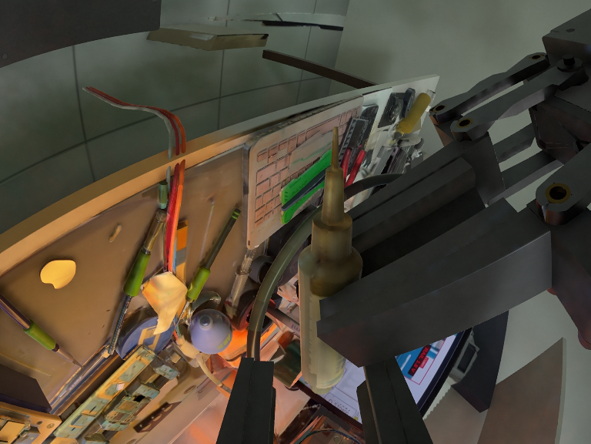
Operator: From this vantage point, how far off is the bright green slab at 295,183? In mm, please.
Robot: 366 millimeters or so.
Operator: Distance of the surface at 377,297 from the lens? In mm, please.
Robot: Roughly 67 millimeters.
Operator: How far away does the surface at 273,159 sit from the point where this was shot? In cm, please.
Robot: Roughly 30.9 centimeters from the viewpoint.
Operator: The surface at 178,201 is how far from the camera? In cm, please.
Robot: I'd say 22.1 centimeters.
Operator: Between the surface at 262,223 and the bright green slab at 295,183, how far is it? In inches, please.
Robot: 2.5 inches or so.
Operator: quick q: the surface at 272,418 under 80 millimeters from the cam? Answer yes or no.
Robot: No.
